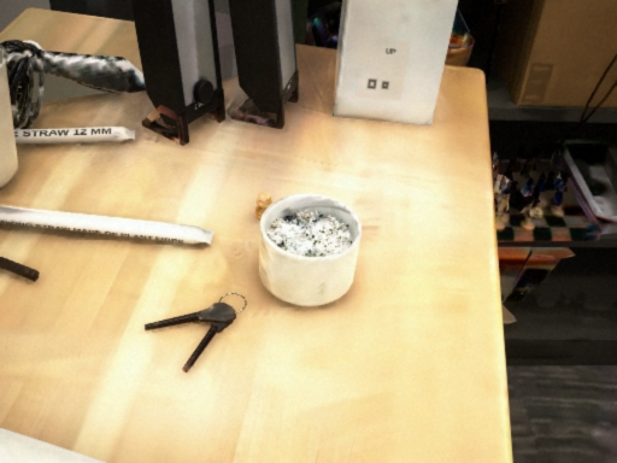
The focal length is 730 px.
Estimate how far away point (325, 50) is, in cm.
92.7
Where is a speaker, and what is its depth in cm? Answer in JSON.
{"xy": [263, 83], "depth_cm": 74.9}
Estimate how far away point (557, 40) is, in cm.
127.2
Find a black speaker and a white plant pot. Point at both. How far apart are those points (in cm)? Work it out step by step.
Black speaker: at (174, 64), depth ≈ 69.1 cm
White plant pot: at (291, 245), depth ≈ 58.4 cm
Gap in the image plane ≈ 20.2 cm
Depth gap = 69.1 − 58.4 = 10.7 cm
Distance = √(gap in the image plane² + depth gap²) = √(20.2² + 10.7²) = 22.9 cm
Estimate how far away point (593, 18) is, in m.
1.25
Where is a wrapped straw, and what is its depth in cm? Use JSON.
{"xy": [78, 138], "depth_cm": 72.6}
